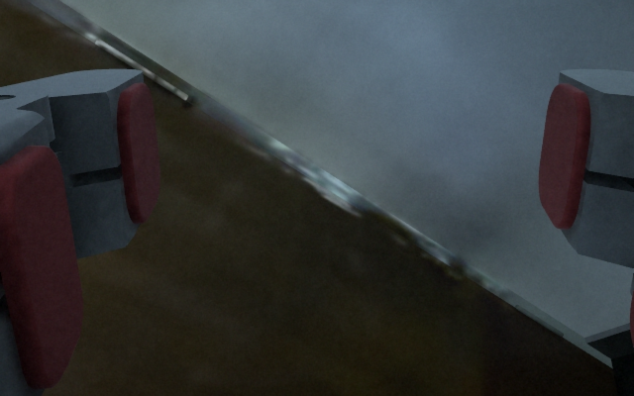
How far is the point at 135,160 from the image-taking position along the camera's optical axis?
0.120 m

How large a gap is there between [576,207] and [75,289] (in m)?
0.098

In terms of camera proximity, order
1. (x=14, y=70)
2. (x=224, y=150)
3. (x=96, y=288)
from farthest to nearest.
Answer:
(x=224, y=150)
(x=14, y=70)
(x=96, y=288)

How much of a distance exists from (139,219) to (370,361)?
2.058ft

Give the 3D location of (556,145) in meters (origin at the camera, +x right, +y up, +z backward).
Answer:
(0.056, 0.012, -0.128)

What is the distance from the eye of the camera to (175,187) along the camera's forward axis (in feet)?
2.126

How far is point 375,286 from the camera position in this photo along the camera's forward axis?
77.6cm

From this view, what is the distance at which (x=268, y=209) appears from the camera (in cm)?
72.1

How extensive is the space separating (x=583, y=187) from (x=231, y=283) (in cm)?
55.2

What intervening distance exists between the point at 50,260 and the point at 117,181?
0.045 meters

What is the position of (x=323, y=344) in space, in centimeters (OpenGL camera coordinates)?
(0.8, -18.0, -67.3)

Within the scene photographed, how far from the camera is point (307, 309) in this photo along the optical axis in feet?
2.241

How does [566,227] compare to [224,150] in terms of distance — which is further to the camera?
[224,150]

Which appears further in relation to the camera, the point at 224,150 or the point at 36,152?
the point at 224,150

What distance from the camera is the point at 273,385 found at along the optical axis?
1.986 ft

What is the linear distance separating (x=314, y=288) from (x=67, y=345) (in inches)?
25.02

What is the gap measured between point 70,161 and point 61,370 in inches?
1.89

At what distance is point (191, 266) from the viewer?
0.612 m

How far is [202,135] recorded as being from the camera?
0.711 m

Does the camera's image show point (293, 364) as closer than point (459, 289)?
Yes

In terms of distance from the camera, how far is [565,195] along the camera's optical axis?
11.8 centimetres

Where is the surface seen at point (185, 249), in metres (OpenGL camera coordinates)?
(-0.148, -0.059, -0.617)

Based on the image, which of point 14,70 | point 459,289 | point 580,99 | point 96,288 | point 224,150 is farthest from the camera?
point 459,289
